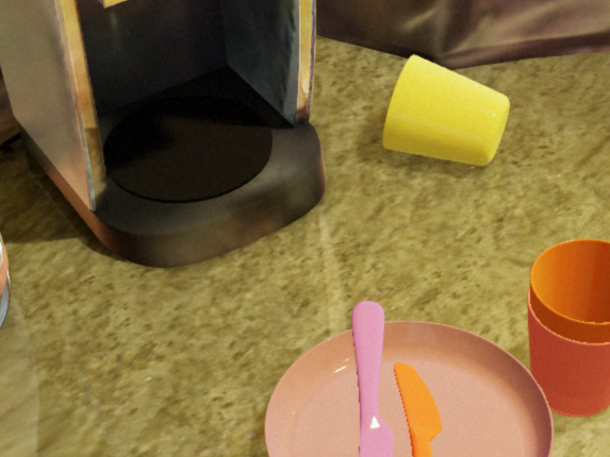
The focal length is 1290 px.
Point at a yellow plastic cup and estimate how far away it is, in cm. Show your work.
Location: (443, 119)
Edges: (391, 98), (502, 135)
Span in the image = sqrt((502 - 391)**2 + (135 - 98)**2) = 117 px
Real span ~ 9.2 cm
Distance = focal length * real span / span in the image = 1290 * 9.2 / 117 = 101.4 cm
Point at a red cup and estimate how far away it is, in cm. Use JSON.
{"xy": [572, 362], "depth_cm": 80.6}
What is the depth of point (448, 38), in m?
1.122
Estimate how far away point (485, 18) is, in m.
1.122
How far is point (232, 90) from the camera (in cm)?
107.0
